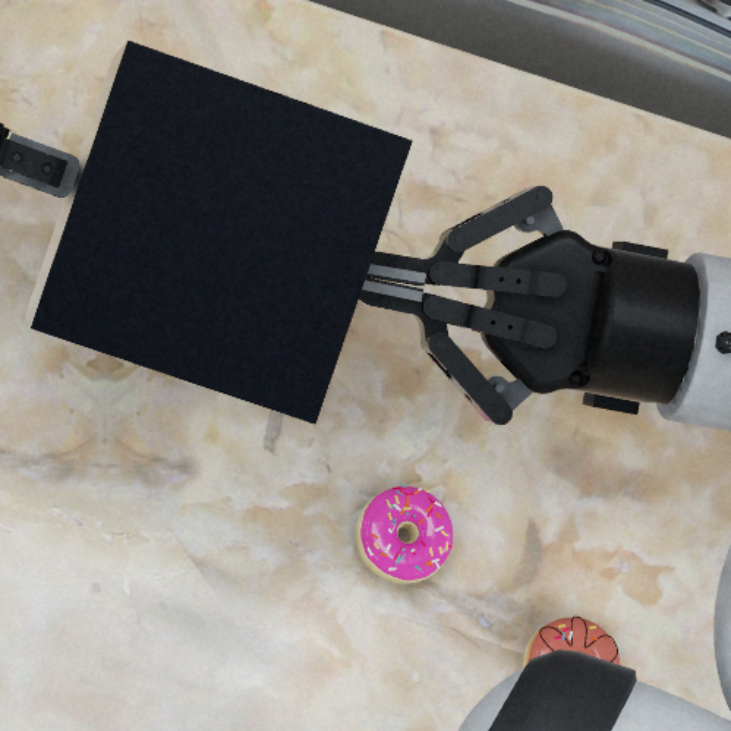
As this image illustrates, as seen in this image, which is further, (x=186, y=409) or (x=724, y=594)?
(x=186, y=409)

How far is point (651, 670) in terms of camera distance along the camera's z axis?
60.88 inches

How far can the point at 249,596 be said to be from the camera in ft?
4.93

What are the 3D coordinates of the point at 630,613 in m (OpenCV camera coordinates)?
(0.153, 0.143, 1.552)

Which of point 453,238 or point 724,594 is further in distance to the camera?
point 453,238

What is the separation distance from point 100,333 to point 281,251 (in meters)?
0.10

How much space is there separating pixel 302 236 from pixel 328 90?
31.1 centimetres

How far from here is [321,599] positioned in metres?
1.51

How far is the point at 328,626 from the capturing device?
1509 mm

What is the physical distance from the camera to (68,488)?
1494 mm

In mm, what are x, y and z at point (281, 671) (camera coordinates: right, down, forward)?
(-47, 171, 1497)

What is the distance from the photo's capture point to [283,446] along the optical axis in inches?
60.15

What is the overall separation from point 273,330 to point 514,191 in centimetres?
34.4

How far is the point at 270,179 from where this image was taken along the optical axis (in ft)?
4.22

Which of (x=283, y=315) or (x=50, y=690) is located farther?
(x=50, y=690)

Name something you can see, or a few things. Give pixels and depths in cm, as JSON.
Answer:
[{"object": "black box", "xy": [229, 251], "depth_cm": 128.5}, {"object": "pink mini donut", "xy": [416, 563], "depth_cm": 150.5}]

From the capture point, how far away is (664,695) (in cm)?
98.8

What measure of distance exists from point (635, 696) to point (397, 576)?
1.749ft
